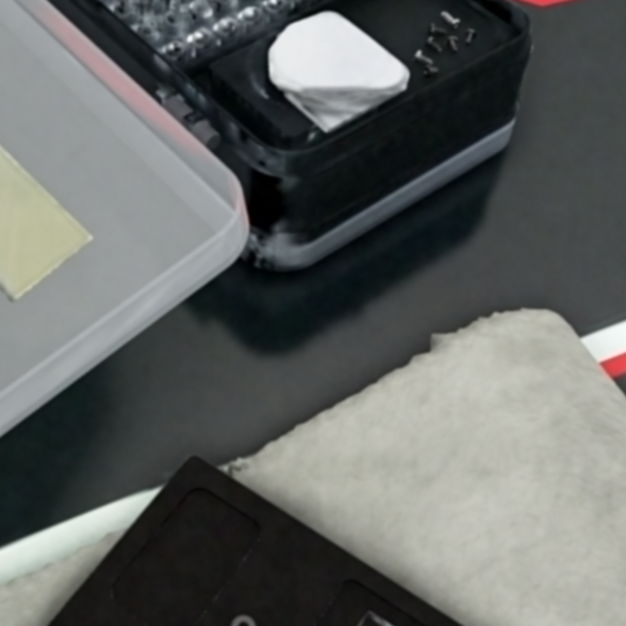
Input: Is the distance from the camera to the spot at pixel column 600, row 253 greater than the distance to the spot at pixel column 185, row 435? Yes or no?
Output: yes
Input: What's the range from the camera to the spot at pixel column 362, row 16?
Output: about 30.3 centimeters
Input: What's the camera's distance to the spot at pixel column 436, row 352?
Output: about 25.0 centimeters
Input: What distance is the spot at pixel column 382, row 128 from the camera at?
Output: about 27.1 centimeters
